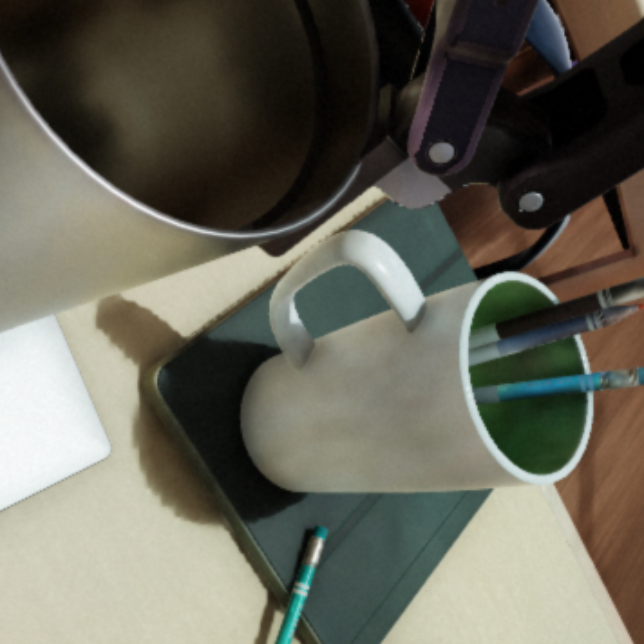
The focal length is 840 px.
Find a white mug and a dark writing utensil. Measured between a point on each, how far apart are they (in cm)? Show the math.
White mug: pixel (326, 424), depth: about 36.1 cm
Dark writing utensil: pixel (549, 313), depth: about 34.6 cm
Difference across the image: about 10.3 cm
Depth difference = 36.1 - 34.6 = 1.5 cm
Total distance = sqrt(difference across the image^2 + depth difference^2) = sqrt(10.3^2 + 1.5^2) = 10.4 cm
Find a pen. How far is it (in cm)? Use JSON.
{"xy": [583, 384], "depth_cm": 34.7}
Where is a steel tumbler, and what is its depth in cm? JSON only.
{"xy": [62, 125], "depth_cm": 23.9}
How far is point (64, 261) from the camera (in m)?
0.149
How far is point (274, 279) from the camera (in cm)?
45.5
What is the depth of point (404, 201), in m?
0.164
